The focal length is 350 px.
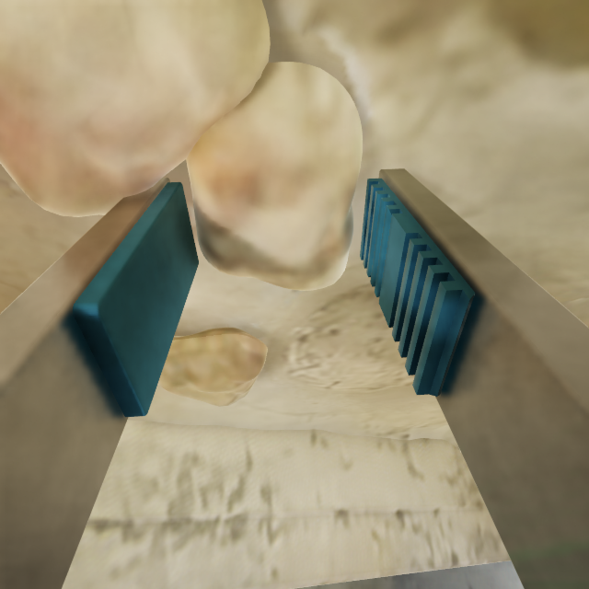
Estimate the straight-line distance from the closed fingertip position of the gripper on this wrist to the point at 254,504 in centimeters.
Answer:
20.1

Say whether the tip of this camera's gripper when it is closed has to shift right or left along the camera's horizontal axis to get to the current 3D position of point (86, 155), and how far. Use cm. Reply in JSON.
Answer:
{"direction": "left", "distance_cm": 3.0}

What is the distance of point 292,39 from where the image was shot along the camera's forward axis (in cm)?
6.2

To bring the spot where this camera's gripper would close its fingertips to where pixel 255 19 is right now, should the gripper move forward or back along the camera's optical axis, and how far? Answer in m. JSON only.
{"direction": "back", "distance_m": 0.034}

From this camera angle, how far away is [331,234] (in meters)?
0.07

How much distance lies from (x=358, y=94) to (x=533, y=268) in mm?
88

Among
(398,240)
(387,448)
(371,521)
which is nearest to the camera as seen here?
(398,240)

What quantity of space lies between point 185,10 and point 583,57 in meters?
0.07

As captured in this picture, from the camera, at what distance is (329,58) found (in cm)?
6.5

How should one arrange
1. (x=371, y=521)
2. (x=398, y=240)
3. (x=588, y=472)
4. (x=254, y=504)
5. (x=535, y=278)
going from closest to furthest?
(x=588, y=472), (x=398, y=240), (x=535, y=278), (x=254, y=504), (x=371, y=521)

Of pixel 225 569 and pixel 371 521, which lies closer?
pixel 225 569

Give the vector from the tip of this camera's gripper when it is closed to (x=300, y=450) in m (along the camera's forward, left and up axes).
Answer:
(0.162, -0.008, -0.129)

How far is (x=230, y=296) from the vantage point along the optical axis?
0.12 metres

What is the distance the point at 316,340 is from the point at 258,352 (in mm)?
29

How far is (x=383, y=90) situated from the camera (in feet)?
0.23

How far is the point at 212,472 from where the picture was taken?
0.710 feet

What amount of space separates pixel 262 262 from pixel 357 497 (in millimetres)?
234

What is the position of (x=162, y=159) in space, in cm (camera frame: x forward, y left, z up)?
(6.1, 2.3, 2.4)

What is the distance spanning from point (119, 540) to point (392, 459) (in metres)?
0.19

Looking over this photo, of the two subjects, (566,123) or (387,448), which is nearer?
(566,123)

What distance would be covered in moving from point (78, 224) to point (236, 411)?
163 millimetres

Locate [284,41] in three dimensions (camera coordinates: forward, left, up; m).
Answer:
(0.062, 0.002, 0.045)

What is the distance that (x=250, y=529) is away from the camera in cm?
21.2

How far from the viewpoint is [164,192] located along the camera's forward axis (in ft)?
0.23

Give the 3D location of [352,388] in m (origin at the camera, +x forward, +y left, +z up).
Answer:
(0.211, -0.035, -0.057)

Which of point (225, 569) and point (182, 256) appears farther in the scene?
point (225, 569)

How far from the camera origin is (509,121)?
0.08 meters
